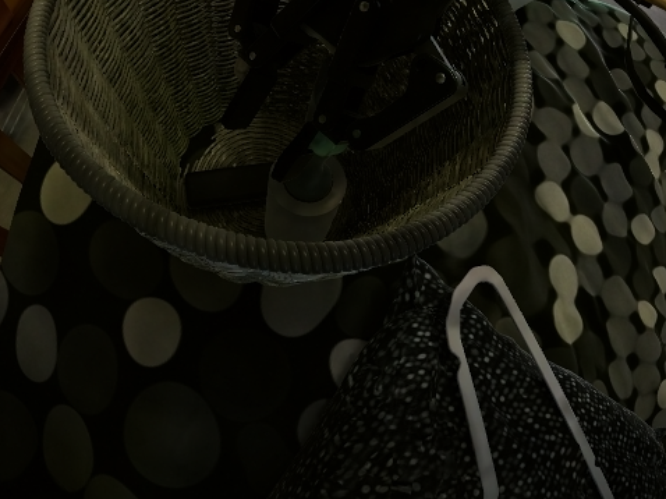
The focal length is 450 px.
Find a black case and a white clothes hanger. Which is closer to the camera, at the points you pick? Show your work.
Black case: at (199, 195), depth ≈ 41.2 cm
White clothes hanger: at (488, 470), depth ≈ 26.6 cm
Depths: 26.6 < 41.2
Closer: white clothes hanger
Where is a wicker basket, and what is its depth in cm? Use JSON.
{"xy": [134, 172], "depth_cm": 30.7}
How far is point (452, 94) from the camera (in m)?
0.18
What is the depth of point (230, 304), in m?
0.40
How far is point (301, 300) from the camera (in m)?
0.42
